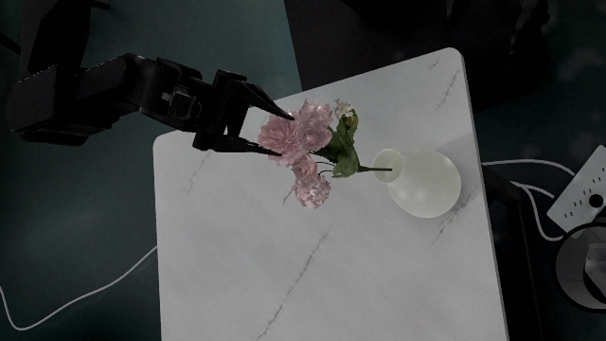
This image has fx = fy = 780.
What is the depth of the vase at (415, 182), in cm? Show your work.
True size ≈ 11.2 cm
Endpoints: (415, 215), (416, 149)
Size in the image = sqrt((416 - 415)^2 + (215 - 149)^2) = 66 px
Distance from the camera = focal length * true size / size in the image = 780 * 11.2 / 66 = 132.4 cm
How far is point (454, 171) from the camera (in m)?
1.27
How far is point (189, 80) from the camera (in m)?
0.98
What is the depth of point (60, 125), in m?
1.13
